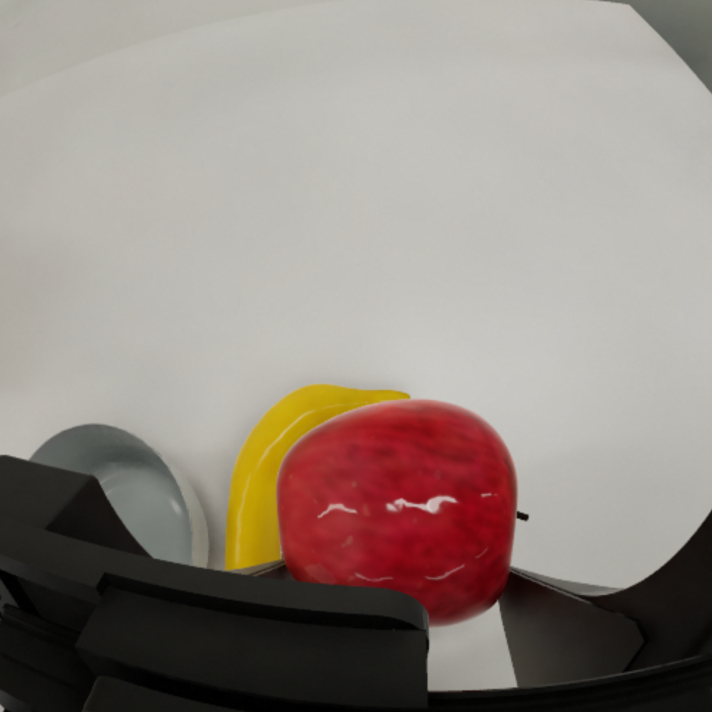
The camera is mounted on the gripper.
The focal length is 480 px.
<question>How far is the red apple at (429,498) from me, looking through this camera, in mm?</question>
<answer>It's 118 millimetres away.</answer>
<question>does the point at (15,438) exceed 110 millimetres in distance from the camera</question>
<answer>yes</answer>
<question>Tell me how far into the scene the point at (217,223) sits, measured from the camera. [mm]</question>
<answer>Estimated at 325 millimetres.</answer>
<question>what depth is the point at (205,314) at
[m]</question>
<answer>About 0.300 metres from the camera.</answer>
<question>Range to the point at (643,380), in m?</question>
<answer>I'd say 0.272 metres.</answer>
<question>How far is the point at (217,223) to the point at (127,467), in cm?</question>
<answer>Estimated: 17.8 centimetres.</answer>
